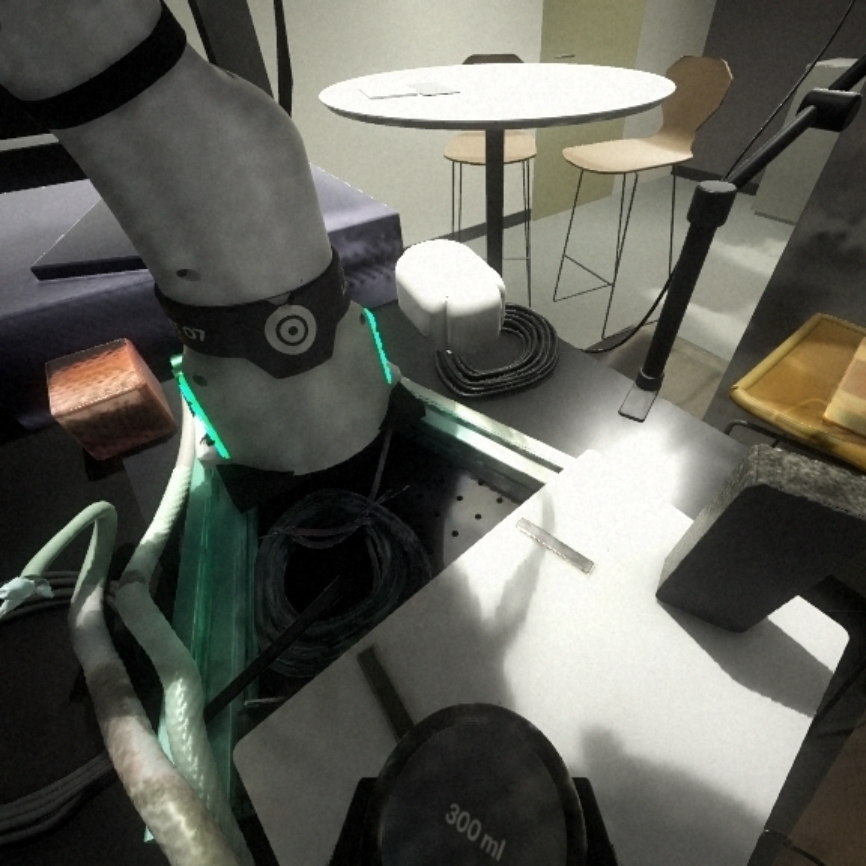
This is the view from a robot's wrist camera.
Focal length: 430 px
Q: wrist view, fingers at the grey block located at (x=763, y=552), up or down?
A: Up.
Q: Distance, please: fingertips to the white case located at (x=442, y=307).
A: 0.421 meters.
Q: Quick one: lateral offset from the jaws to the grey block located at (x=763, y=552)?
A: Right by 0.137 meters.
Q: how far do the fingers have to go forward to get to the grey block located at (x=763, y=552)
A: 0.069 meters.
